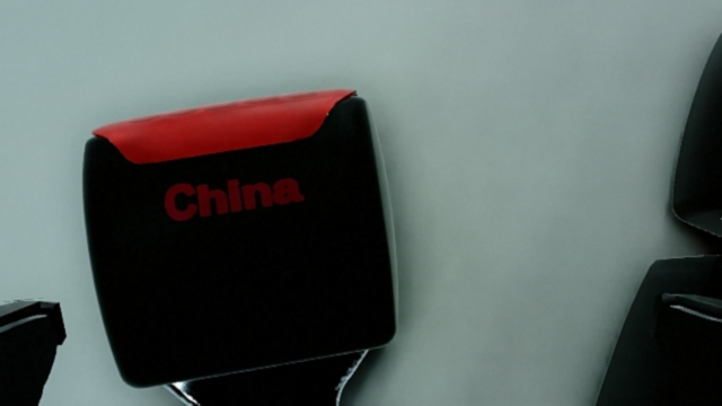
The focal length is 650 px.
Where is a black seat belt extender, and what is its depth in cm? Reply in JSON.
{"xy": [227, 247], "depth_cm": 9.9}
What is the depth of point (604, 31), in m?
0.14
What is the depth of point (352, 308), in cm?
10.2
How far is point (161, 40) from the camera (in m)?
0.14
